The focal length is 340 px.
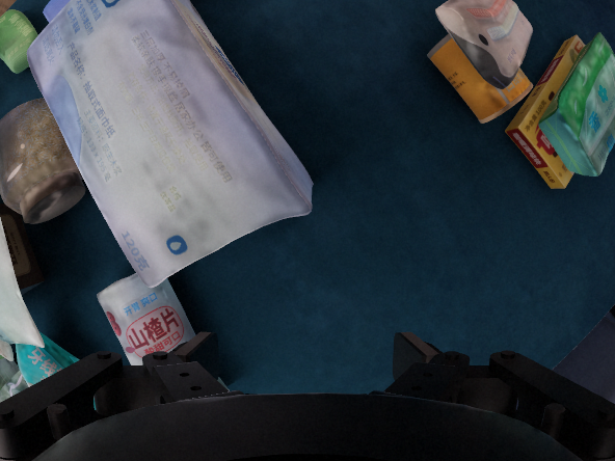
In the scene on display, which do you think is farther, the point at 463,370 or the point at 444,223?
the point at 444,223

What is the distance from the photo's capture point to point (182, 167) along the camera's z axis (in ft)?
0.490

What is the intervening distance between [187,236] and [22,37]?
283 mm

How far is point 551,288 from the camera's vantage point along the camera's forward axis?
27.3 cm

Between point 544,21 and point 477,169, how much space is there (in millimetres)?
199

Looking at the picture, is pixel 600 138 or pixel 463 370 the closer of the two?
pixel 463 370

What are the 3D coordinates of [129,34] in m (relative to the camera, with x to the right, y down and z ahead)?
(-0.093, -0.103, 0.141)

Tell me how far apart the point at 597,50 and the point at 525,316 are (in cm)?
26.0

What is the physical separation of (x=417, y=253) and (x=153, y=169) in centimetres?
20.6

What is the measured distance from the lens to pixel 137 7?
14.0cm

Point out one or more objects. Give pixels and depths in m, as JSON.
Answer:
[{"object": "small green package", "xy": [9, 27], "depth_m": 0.198}, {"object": "pale lavender package", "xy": [168, 147], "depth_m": 0.148}, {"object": "pale pink package", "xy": [492, 20], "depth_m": 0.181}, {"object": "green soft pack", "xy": [594, 100], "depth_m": 0.195}, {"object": "yellow curry box", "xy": [570, 48], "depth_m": 0.228}]

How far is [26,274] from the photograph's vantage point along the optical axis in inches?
9.37

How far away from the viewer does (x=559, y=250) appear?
0.885 feet

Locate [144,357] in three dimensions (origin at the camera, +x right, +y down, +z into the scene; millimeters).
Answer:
(-52, 40, 95)

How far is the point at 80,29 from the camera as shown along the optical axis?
14.0 centimetres

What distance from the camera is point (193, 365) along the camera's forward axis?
0.259 ft

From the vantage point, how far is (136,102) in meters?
0.145

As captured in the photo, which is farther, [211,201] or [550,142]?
[550,142]
